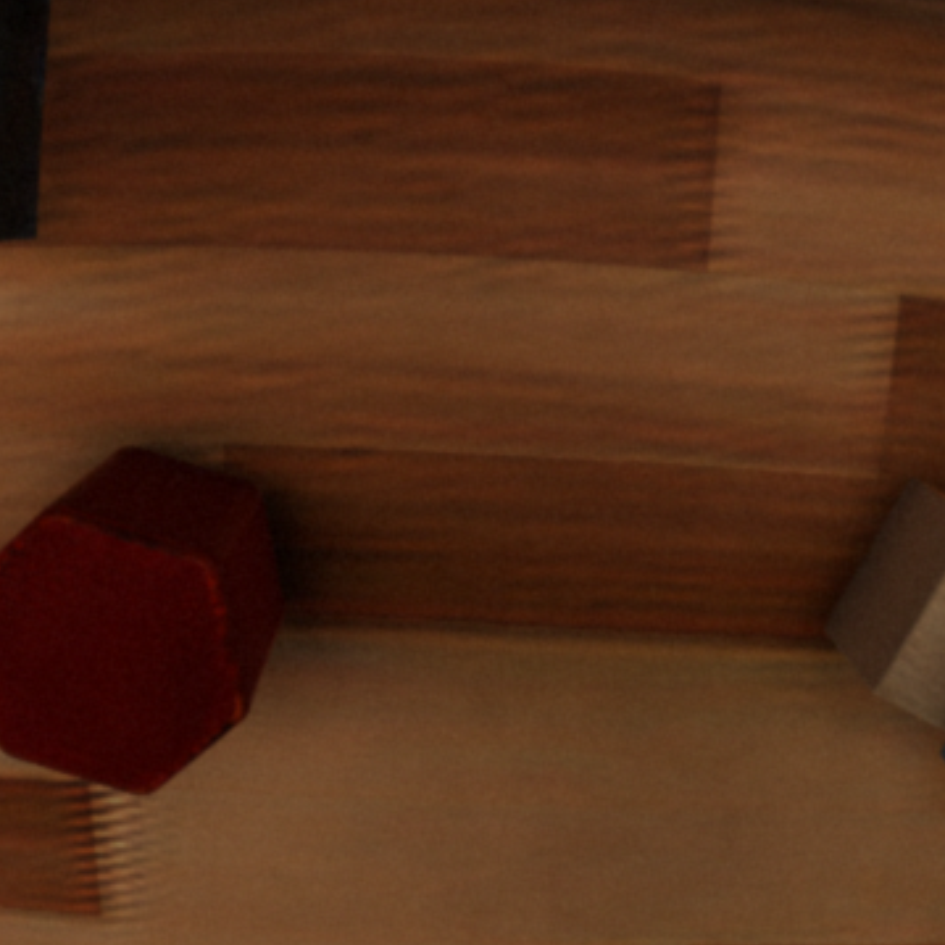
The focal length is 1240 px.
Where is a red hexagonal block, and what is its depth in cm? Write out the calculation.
Location: (77, 683)
Opposite edges: (42, 513), (223, 734)
Span in pixels = √((223 - 42)² + (734 - 513)²) = 286 px
Physical span ≈ 3.8 cm
Distance from the camera = focal length · physical span / span in pixels = 1240 · 3.8 / 286 = 16.5 cm
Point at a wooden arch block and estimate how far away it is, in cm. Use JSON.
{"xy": [943, 635], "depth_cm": 17.2}
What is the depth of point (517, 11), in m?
0.17
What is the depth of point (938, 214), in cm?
17.8
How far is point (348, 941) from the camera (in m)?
0.22
